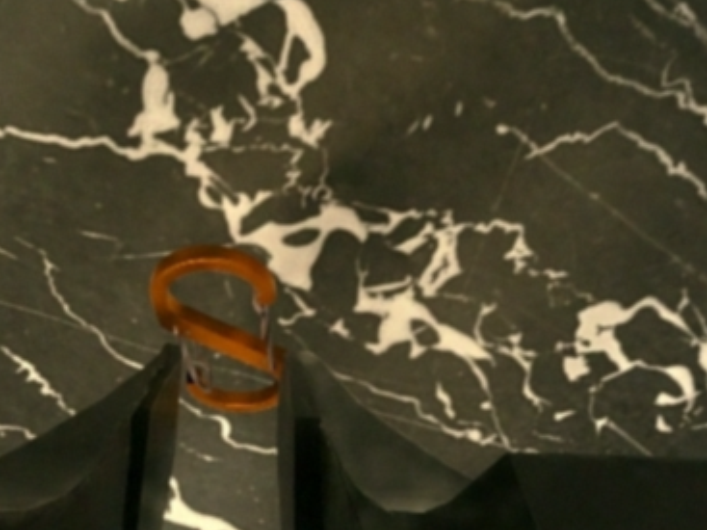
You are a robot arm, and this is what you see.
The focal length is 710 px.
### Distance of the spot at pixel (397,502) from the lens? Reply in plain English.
The spot at pixel (397,502) has a depth from the camera of 70 mm.

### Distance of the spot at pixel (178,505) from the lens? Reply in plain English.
The spot at pixel (178,505) has a depth from the camera of 224 mm.

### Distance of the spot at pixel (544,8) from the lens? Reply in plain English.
The spot at pixel (544,8) has a depth from the camera of 164 mm.

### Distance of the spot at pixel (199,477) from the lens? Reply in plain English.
The spot at pixel (199,477) has a depth from the camera of 219 mm.

